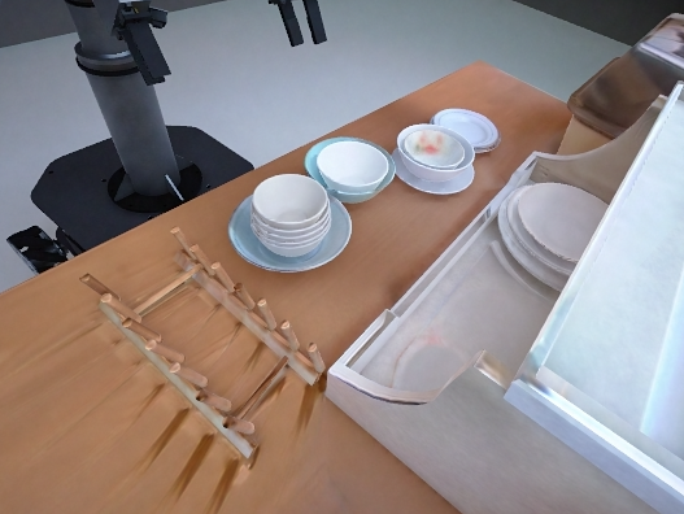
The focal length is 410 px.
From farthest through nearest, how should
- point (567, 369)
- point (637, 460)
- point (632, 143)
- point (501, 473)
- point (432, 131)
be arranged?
1. point (432, 131)
2. point (632, 143)
3. point (501, 473)
4. point (567, 369)
5. point (637, 460)

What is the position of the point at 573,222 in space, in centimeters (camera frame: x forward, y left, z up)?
(65.1, -39.2, 5.9)

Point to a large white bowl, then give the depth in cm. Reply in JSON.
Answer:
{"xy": [417, 170], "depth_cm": 70.2}

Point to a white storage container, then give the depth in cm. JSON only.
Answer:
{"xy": [527, 428], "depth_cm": 26.3}

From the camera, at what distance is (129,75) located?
101.1cm

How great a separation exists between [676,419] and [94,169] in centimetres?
150.4

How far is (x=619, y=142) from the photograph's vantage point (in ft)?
1.984

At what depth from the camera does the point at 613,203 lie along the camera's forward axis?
0.334 m

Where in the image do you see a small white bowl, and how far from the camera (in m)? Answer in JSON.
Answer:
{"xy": [284, 192], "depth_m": 0.606}

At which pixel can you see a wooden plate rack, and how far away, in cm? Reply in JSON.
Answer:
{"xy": [240, 309], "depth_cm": 55.9}

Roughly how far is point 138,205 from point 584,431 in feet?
4.169

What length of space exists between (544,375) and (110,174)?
55.17 inches

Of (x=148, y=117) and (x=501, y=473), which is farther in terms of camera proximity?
(x=148, y=117)

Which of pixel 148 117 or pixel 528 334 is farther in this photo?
pixel 148 117

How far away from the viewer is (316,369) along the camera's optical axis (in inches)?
19.94

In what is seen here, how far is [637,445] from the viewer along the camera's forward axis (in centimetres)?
21.3

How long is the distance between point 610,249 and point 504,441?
181 millimetres

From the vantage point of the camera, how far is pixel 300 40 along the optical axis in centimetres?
81.0

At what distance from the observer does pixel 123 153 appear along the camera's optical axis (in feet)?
3.844

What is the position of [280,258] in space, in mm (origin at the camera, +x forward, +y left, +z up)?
(617, 83, 0)

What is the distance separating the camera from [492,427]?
0.292 meters
